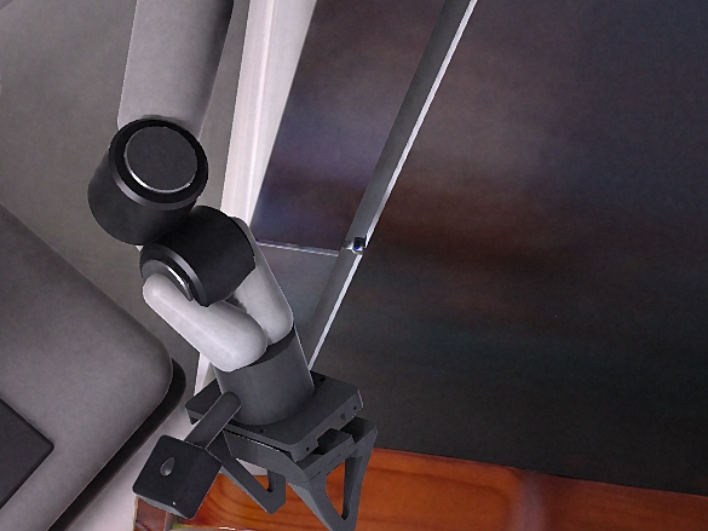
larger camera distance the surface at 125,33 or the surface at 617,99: the surface at 125,33
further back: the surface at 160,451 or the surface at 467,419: the surface at 467,419
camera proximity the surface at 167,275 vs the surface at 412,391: the surface at 167,275
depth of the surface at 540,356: 277 cm
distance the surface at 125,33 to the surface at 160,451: 122 cm
